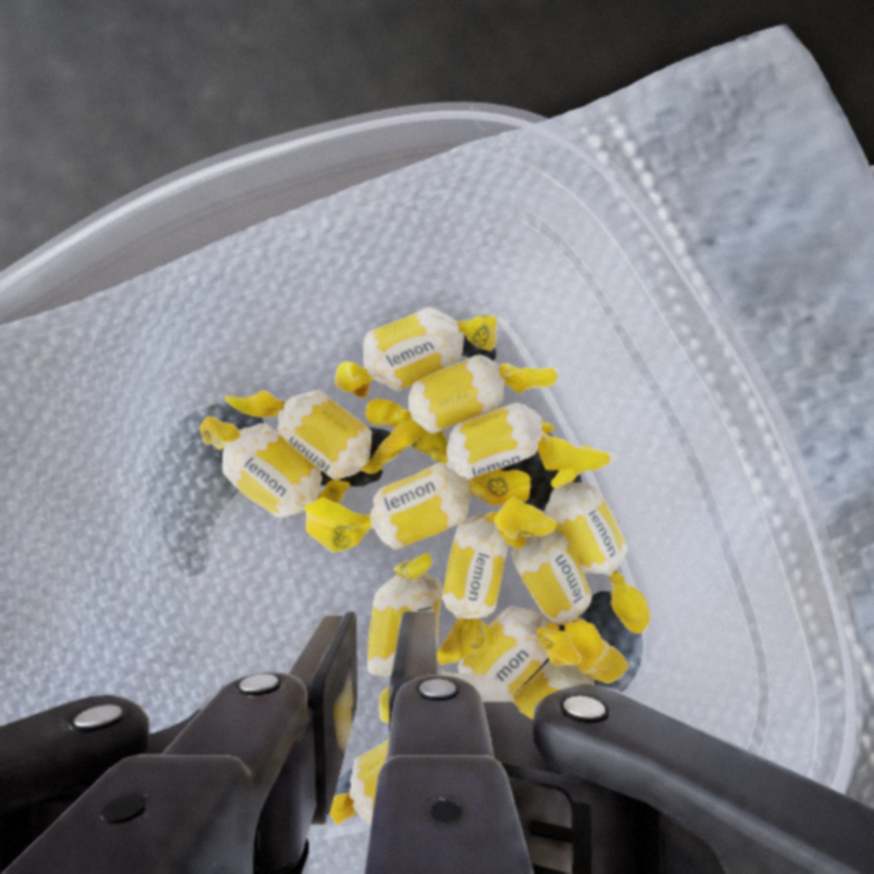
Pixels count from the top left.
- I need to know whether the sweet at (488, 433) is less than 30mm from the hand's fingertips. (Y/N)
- N
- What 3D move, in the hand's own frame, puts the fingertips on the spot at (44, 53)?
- 111mm left, then 169mm up, then 48mm forward
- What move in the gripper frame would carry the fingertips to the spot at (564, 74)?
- 51mm right, then 162mm up, then 46mm forward
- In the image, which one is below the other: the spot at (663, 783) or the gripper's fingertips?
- the spot at (663, 783)
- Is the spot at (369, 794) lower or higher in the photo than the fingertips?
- lower
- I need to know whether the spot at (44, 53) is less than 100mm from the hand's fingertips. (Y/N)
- N
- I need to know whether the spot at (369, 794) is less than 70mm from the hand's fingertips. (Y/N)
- Y
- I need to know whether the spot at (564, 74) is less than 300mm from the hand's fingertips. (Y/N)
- Y
